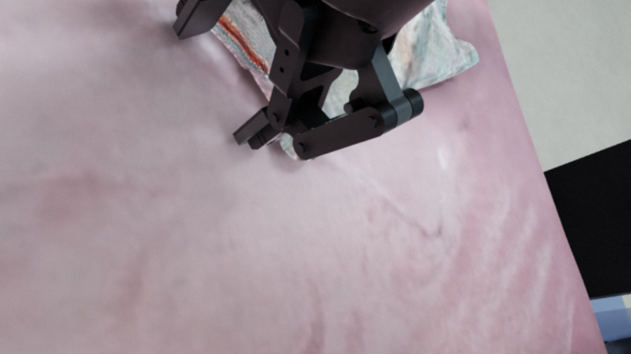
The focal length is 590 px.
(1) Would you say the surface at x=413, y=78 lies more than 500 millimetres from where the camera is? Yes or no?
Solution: No
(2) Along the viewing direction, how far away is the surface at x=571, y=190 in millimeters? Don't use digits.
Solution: Six hundred twenty-one millimetres
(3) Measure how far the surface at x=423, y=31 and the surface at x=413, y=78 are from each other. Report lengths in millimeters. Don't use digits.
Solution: Thirty millimetres
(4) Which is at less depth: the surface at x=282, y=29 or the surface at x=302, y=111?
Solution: The surface at x=282, y=29
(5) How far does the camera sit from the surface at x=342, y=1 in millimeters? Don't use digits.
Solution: One hundred eighty-seven millimetres
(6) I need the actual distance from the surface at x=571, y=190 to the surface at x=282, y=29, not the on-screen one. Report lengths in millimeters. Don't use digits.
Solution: Four hundred ninety-one millimetres
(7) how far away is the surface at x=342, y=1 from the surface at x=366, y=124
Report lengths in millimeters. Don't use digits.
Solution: Fifty-one millimetres
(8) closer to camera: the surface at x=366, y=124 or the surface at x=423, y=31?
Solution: The surface at x=366, y=124
